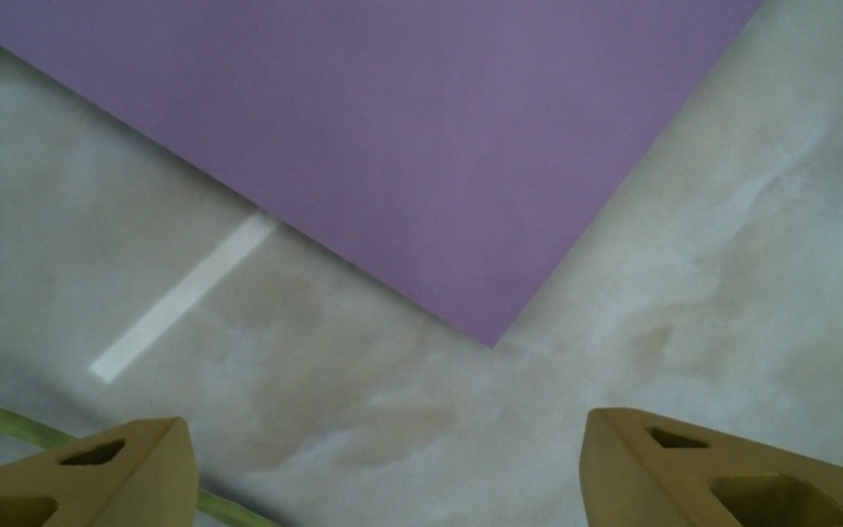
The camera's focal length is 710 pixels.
Query: fingertips to the surface at (366, 6), forward component along the approach axis only in meters? Tell me briefly.
Result: About 0.073 m.
Query: How far do I shift left or right to line up with the surface at (366, 6) in meters? Tell me briefly.
Result: 0.004 m to the left, roughly.
Query: am I lined up on the surface at (427, 80) to within 0.011 m
Result: no
Query: Exercise: find the lateral displacement from the fingertips to the surface at (441, 157). (in meters) Tell me briefly.
Result: Looks like 0.011 m to the right.
Query: I want to know how far the surface at (441, 157) is from the camera. (in meters) Tell me briefly.
Result: Looks like 0.148 m.
Query: Tell me whether the jaws would still fall short of the surface at (427, 80) once pushed 0.05 m along their axis.
Result: yes
